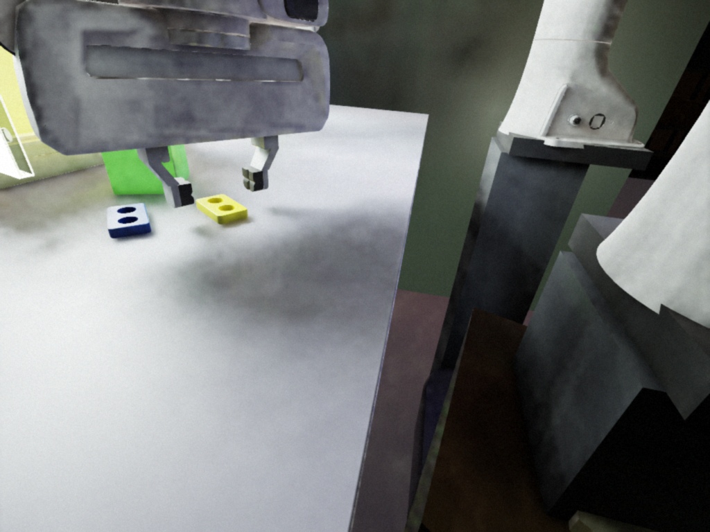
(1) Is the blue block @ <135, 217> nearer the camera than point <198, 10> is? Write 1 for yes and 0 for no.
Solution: 0
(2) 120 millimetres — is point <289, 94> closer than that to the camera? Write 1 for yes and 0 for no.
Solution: 0
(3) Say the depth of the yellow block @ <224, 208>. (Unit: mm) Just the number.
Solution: 289
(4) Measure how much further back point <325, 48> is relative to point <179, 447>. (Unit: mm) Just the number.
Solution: 146
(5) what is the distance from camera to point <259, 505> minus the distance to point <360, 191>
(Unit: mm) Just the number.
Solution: -254
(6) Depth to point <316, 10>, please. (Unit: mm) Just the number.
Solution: 242
